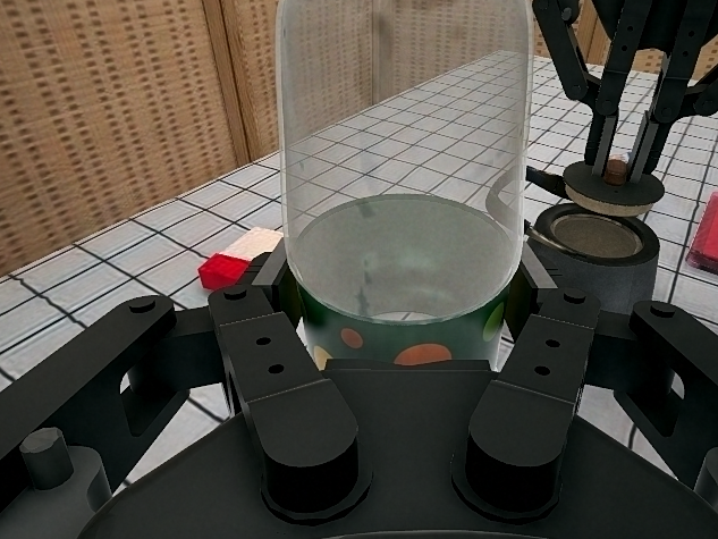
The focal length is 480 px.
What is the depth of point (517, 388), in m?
0.070
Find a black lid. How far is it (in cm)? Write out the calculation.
Location: (606, 201)
Endpoints: (566, 187), (664, 187)
Span in the image = 664 − 566 = 98 px
Real span ≈ 5.7 cm
Depth = focal length × real span / span in the image = 480 × 5.7 / 98 = 27.9 cm
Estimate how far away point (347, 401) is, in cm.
7.9
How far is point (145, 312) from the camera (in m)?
0.102
